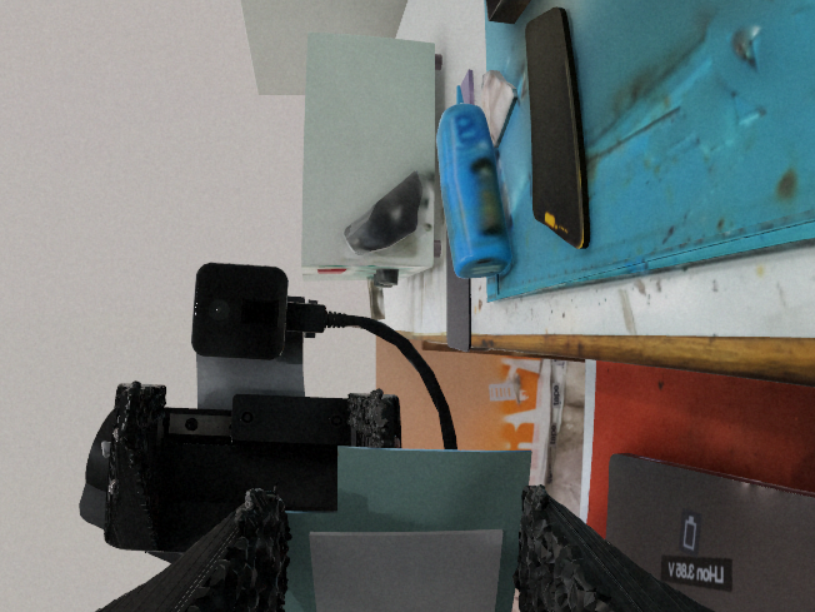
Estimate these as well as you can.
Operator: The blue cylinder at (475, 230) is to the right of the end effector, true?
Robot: yes
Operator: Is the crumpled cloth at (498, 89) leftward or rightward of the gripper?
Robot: right
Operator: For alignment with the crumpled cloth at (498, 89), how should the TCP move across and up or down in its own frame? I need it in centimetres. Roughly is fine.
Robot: right by 7 centimetres, then up by 7 centimetres
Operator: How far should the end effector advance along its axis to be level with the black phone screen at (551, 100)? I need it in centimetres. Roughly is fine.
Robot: 24 centimetres
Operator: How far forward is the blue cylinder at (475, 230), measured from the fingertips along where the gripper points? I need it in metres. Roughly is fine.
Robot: 0.28 metres
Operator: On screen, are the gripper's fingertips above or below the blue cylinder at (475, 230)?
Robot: below
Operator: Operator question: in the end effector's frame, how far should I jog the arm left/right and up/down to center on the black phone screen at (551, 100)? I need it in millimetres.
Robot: right by 82 millimetres, then up by 63 millimetres
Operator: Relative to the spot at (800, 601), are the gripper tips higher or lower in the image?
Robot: higher
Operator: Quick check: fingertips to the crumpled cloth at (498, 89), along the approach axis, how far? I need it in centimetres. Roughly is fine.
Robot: 33 centimetres
